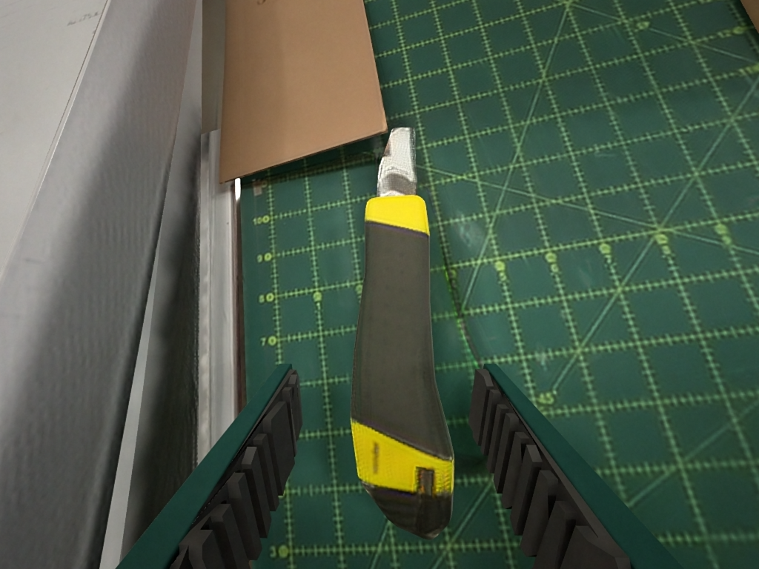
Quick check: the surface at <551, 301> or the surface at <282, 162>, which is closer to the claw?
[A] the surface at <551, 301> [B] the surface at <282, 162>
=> [A]
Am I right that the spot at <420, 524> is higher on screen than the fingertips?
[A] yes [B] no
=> [B]
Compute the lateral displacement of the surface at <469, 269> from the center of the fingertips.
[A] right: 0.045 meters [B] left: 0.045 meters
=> [A]
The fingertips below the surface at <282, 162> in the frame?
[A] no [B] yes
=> [B]
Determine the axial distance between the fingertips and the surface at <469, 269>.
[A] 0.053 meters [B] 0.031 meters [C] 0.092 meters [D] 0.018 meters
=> [A]
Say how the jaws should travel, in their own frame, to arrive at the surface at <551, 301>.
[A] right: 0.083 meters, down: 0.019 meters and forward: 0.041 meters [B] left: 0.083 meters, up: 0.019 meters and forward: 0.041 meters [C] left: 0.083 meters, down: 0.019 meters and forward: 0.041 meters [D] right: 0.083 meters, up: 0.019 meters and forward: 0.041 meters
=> [D]
